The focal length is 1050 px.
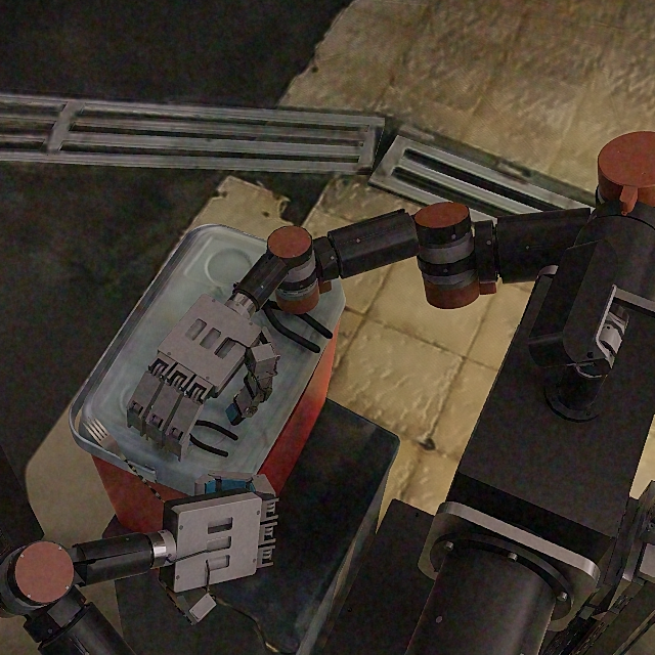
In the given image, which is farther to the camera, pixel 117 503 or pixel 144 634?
pixel 144 634

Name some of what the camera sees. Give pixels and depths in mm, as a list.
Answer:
- grey drain grate [50,155]: 3130 mm
- black pliers [304,342]: 1626 mm

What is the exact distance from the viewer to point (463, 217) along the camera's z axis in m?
1.614

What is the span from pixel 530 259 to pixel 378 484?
0.564m

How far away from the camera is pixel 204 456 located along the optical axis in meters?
1.518

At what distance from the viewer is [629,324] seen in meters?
1.281

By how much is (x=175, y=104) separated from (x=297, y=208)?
54.5 centimetres

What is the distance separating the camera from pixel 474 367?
111.49 inches

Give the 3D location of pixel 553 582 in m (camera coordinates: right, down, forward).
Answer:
(0.246, 0.278, 1.148)

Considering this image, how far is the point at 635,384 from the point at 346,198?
6.527ft

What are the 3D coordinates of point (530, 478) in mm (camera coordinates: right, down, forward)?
(222, 165, 1154)

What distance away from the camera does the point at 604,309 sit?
109.3 centimetres

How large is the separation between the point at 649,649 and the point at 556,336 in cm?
71.9

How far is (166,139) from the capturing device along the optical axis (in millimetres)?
3202

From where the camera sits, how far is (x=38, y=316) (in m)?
2.835

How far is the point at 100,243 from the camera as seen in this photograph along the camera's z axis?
2991 millimetres

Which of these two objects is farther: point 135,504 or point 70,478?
point 70,478

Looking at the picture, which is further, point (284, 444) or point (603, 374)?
point (284, 444)
